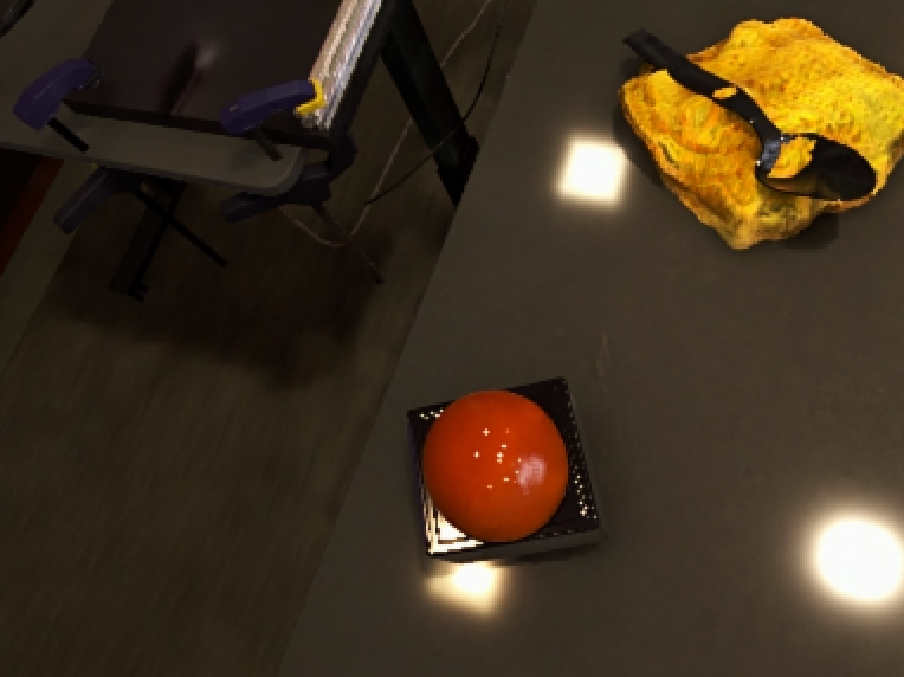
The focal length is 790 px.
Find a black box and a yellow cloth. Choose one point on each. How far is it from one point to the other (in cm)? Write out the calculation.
Black box: at (519, 462), depth ~ 44.9 cm
Yellow cloth: at (725, 192), depth ~ 55.3 cm
Gap in the image plane ~ 23.0 cm
Depth gap = 55.3 - 44.9 = 10.4 cm
Total distance = sqrt(gap in the image plane**2 + depth gap**2) = sqrt(23.0**2 + 10.4**2) = 25.2 cm
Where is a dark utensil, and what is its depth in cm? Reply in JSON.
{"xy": [836, 162], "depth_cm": 51.8}
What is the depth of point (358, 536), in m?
0.578
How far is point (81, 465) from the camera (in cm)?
179.0
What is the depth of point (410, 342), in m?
0.625
